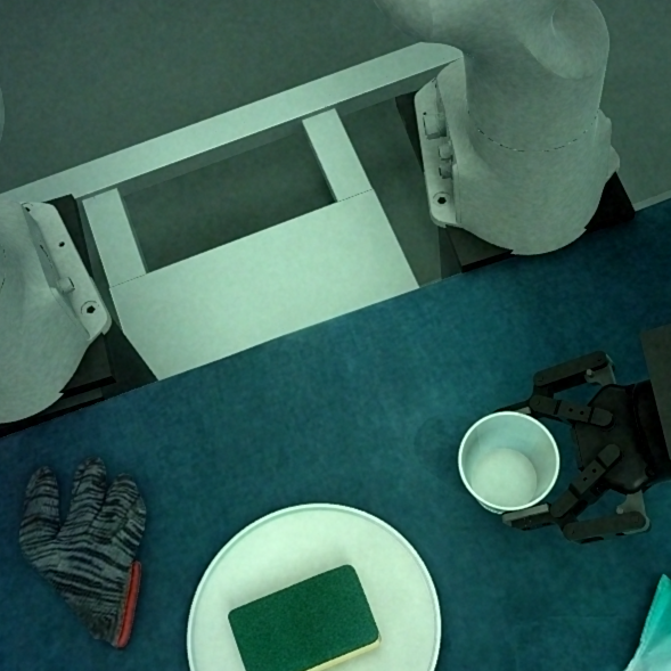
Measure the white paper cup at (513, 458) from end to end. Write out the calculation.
Real size ~ 7.6 cm
Endpoints: (464, 483), (553, 438)
Size in the image = sqrt((553 - 464)**2 + (483 - 438)**2) = 100 px
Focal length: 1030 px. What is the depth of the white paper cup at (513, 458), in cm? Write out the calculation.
Distance = focal length * real size / size in the image = 1030 * 7.6 / 100 = 78.3 cm
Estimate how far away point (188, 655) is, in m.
0.806
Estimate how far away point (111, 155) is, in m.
1.684
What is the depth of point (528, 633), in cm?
81.8
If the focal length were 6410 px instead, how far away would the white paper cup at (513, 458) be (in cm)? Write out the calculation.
Distance = focal length * real size / size in the image = 6410 * 7.6 / 100 = 487.2 cm
